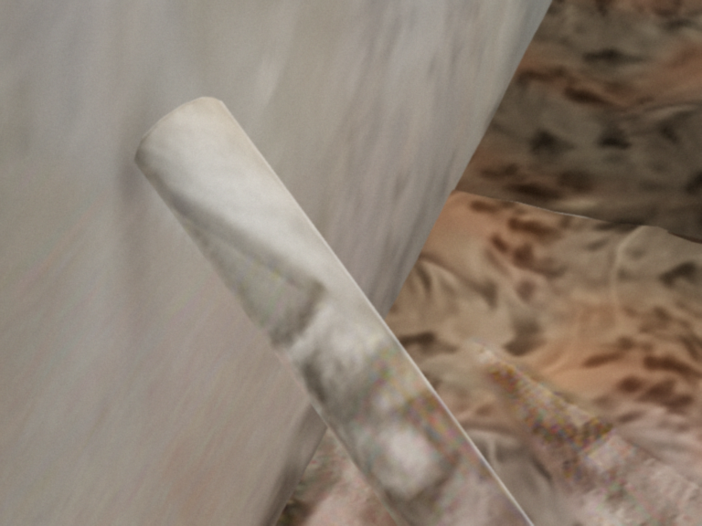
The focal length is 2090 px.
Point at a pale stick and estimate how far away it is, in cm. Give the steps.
Position in the image: (302, 332)
Endpoints: (285, 367), (371, 304)
Apparent size = √((371 - 285)² + (367 - 304)²) = 107 px
Actual size ≈ 2.3 cm
Distance = focal length × actual size / apparent size = 2090 × 2.3 / 107 = 44.9 cm
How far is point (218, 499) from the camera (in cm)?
59.5
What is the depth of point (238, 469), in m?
0.608
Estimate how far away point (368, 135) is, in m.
0.671
